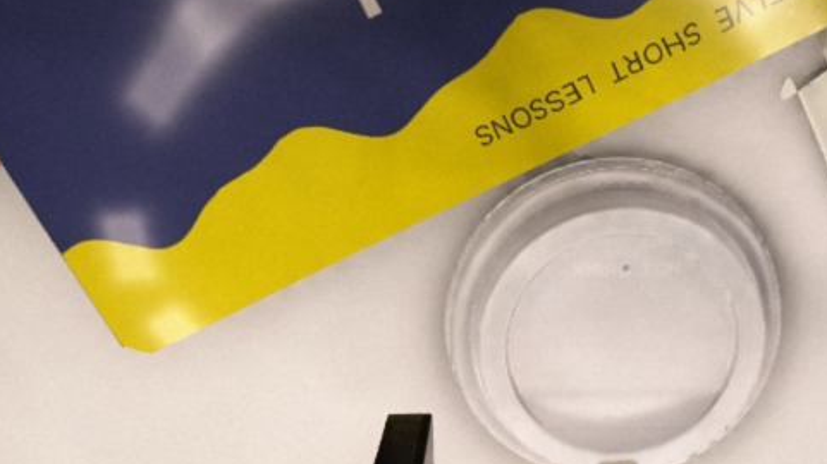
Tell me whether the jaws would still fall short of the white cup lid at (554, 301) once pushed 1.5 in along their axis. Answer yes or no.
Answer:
Yes.
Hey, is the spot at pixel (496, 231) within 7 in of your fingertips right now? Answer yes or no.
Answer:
Yes.
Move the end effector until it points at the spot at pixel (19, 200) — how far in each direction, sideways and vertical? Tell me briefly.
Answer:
Approximately 6.2 in left and 0.7 in up.
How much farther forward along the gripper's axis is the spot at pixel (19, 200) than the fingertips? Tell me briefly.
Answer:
4.1 in or so.
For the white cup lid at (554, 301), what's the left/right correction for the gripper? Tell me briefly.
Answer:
Close to 0.7 in left.
